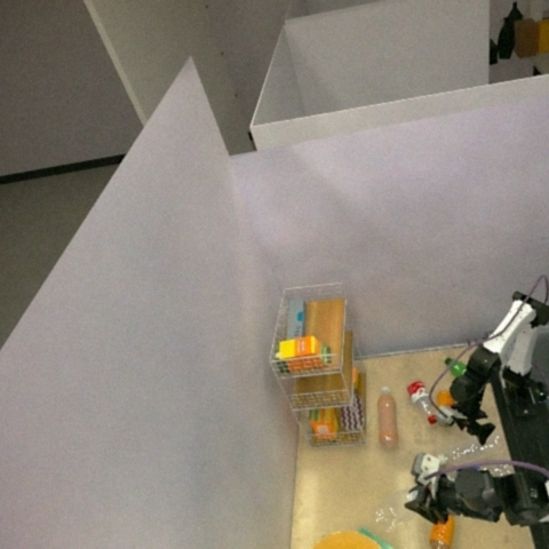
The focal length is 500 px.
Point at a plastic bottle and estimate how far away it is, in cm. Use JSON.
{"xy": [389, 410], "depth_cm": 173.3}
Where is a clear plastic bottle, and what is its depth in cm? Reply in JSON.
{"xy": [383, 511], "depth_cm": 115.4}
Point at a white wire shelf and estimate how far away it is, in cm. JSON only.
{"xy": [328, 382], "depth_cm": 163.1}
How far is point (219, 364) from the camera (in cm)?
117.9
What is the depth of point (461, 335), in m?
1.999
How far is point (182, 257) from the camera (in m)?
1.067
